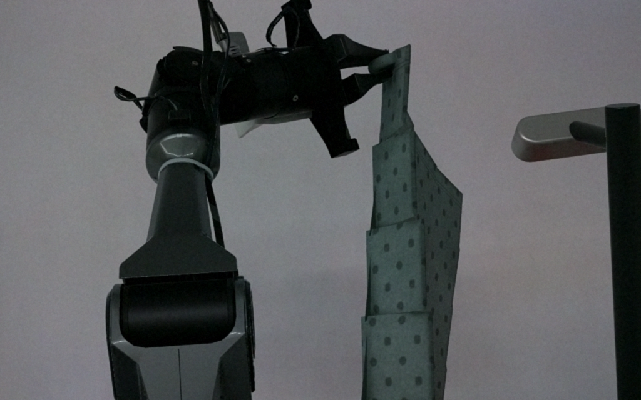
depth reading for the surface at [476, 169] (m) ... 1.72
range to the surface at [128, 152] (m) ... 1.62
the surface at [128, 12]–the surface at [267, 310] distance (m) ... 0.40
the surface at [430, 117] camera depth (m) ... 1.69
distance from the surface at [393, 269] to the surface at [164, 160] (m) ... 0.29
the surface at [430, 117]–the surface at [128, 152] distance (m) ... 0.37
